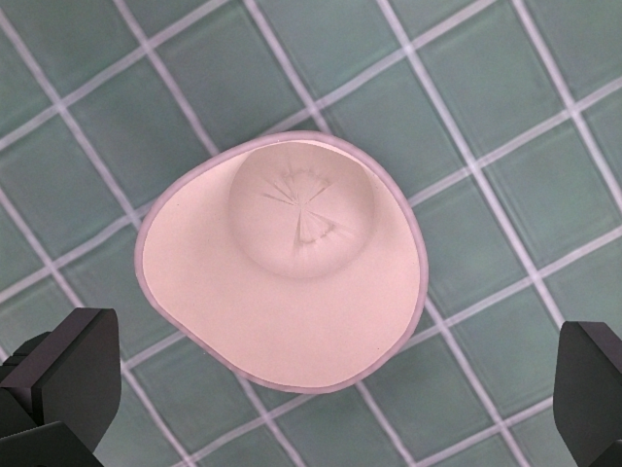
Q: What's the distance to the white paper cup at pixel [317, 293] from the camera position?
A: It's about 0.254 m away.
Q: What's the camera depth reading for the surface at [342, 143]?
A: About 0.184 m from the camera.
Q: The surface at [604, 67] is how far from the camera?
A: 0.254 m.
Q: Estimate how far the white paper cup at pixel [317, 293] lies from the surface at [468, 264] in the physical scene.
A: I'd say 0.060 m.
Q: From where this photo was taken, how far away is the surface at [134, 275]?
A: About 0.280 m from the camera.
Q: Camera distance of the surface at [468, 264]?
A: Around 0.273 m.
Q: Range to the surface at [432, 255]?
A: I'd estimate 0.273 m.
